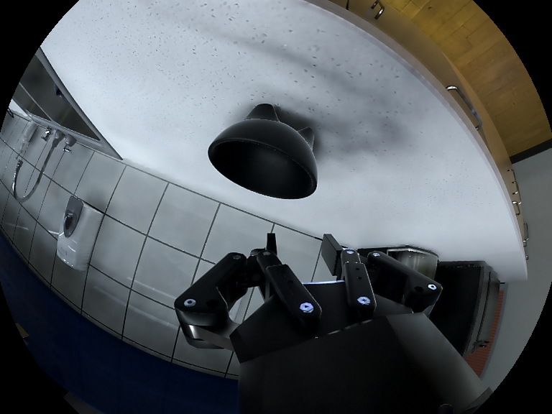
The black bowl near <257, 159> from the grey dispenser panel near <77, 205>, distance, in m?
It's about 0.638m.
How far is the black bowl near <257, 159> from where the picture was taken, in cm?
Maybe 25.5cm.
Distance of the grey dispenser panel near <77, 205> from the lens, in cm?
Estimated at 40.4cm.
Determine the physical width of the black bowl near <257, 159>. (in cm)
Something like 9.8cm.
